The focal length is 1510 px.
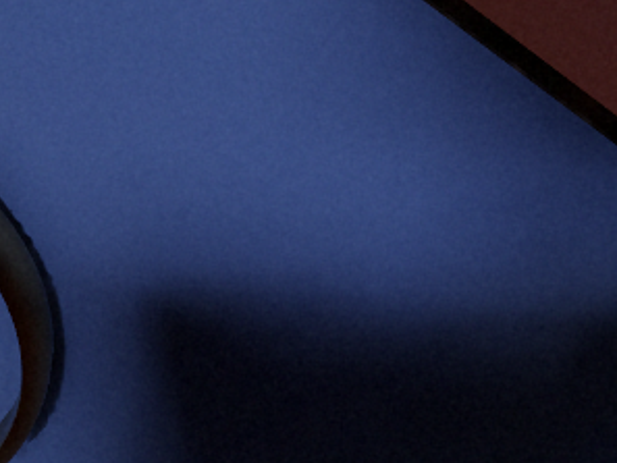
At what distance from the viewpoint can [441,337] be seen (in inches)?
6.94

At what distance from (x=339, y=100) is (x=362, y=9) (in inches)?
0.43

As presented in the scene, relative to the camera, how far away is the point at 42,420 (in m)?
0.19

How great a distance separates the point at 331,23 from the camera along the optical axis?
6.03 inches

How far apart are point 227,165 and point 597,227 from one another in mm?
40

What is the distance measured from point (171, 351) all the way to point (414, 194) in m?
0.04

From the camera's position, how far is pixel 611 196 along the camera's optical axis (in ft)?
0.54

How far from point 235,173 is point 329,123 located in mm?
12

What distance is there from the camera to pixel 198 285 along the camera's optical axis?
0.573 ft

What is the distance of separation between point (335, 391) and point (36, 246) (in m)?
0.04

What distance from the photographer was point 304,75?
0.515ft

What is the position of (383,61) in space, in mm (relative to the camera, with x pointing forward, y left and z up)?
(155, -8, 17)

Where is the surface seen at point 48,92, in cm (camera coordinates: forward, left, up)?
(16.0, 2.8, 1.5)

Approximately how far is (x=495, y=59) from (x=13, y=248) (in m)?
0.06

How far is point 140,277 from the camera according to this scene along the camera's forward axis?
0.572 ft

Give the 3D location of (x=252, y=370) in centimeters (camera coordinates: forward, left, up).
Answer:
(18.2, 0.7, -1.7)

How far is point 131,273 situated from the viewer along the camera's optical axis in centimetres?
17.4

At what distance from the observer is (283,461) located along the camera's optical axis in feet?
0.62
